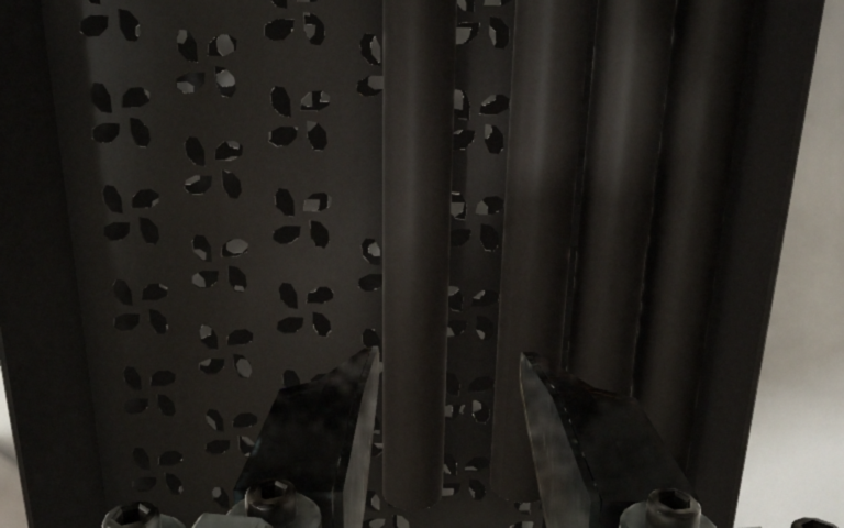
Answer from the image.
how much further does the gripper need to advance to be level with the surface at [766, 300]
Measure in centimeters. 3.5cm.
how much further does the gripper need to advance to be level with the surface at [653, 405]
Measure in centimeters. 5.5cm.
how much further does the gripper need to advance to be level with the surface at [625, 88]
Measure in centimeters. 5.2cm.
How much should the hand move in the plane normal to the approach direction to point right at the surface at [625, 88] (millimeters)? 45mm right, 51mm up.
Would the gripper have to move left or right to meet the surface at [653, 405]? Right.
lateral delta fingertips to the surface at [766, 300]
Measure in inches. 3.1in right.
